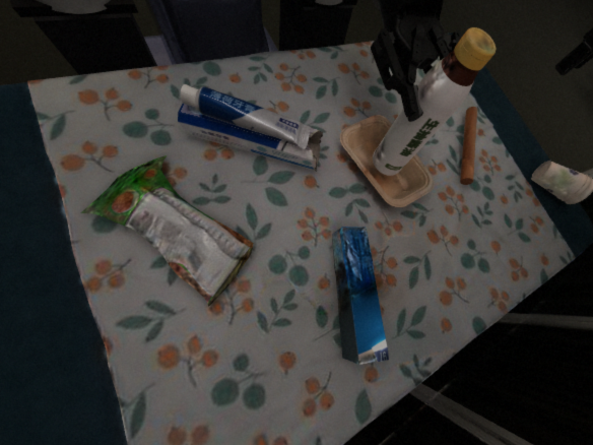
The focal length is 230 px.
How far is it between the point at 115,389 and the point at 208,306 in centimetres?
13.8

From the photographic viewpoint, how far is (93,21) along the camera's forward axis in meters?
0.528

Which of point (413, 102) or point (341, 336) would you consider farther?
point (341, 336)

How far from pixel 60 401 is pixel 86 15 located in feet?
2.034

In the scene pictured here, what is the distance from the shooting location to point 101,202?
37.5 centimetres

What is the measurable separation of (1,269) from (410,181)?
0.629 m

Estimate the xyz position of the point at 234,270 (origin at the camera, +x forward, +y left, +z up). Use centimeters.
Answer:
(35.8, 8.1, -8.1)

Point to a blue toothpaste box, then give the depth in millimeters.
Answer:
(304, 157), 408 millimeters

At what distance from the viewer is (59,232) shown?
14.83 inches

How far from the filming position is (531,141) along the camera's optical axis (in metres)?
0.534

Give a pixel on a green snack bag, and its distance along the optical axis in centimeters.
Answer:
(175, 230), 36.1 centimeters

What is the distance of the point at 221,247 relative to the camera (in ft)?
1.194

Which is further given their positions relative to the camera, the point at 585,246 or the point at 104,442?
the point at 585,246

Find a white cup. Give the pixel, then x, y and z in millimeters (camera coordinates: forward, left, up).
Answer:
[558,186], at (440, -636, 80)

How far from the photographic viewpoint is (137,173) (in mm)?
396

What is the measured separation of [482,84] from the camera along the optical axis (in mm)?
591

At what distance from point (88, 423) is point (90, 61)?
0.640 meters

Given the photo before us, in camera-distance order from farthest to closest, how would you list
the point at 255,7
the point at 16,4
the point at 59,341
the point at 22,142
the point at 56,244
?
the point at 255,7 → the point at 16,4 → the point at 22,142 → the point at 56,244 → the point at 59,341

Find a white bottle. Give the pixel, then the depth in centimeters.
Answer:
(447, 89), 25.5 centimeters

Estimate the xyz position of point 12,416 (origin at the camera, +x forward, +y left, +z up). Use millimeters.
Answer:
(297, 305, -225)

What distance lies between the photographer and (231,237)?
0.374 metres
